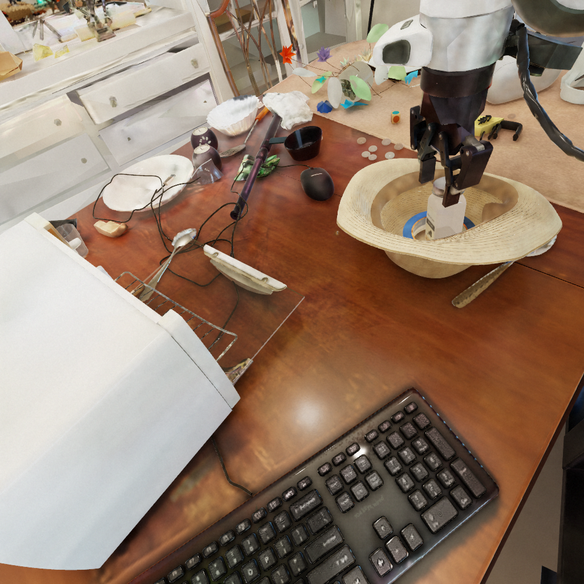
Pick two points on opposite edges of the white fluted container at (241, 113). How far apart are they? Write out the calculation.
Physical size ≈ 13.8 cm
Edge pixels: (214, 128), (258, 104)
Size in pixels = √((258 - 214)² + (128 - 104)²) = 50 px
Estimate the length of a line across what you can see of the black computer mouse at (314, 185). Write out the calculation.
Physical size ≈ 6.2 cm
Edge pixels: (304, 190), (331, 177)
Size in pixels = √((331 - 304)² + (190 - 177)²) = 30 px
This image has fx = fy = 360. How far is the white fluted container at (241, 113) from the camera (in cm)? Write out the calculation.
Distance from the camera = focal length · physical size / size in pixels = 360 · 13.8 / 50 = 99.4 cm
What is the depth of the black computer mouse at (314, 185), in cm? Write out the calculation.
Distance from the camera = focal length · physical size / size in pixels = 360 · 6.2 / 30 = 74.4 cm
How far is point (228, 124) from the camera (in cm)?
103.0
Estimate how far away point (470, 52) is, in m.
0.347
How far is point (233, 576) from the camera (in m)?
0.349
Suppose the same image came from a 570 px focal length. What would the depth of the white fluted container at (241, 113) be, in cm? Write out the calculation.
Distance from the camera = focal length · physical size / size in pixels = 570 · 13.8 / 50 = 157.3 cm
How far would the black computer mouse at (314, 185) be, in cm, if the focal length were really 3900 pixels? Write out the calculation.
Distance from the camera = focal length · physical size / size in pixels = 3900 · 6.2 / 30 = 806.0 cm
